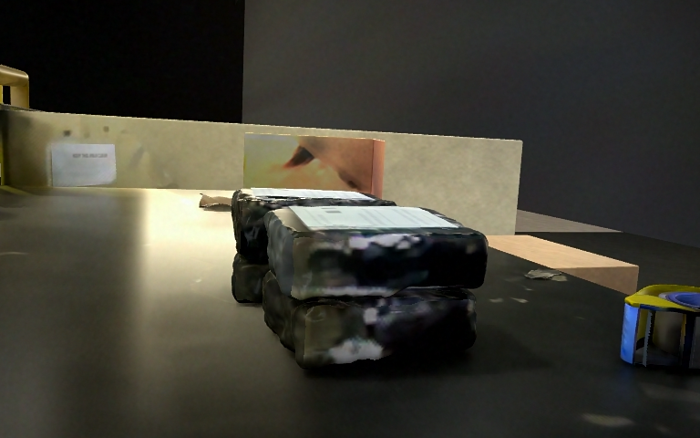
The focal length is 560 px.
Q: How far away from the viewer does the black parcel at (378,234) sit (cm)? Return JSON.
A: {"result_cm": 47.1}
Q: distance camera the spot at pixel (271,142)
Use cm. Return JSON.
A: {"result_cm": 129.4}
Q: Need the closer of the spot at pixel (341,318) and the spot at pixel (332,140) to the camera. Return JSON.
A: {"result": "spot at pixel (341,318)"}
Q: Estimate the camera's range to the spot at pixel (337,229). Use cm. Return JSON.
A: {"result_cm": 47.3}
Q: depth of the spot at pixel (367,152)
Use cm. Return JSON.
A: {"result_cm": 126.9}
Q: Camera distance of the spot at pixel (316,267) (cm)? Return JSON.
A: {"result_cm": 45.6}
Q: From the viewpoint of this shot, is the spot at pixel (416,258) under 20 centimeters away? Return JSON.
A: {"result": false}
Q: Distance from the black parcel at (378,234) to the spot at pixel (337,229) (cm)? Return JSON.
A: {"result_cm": 3.5}
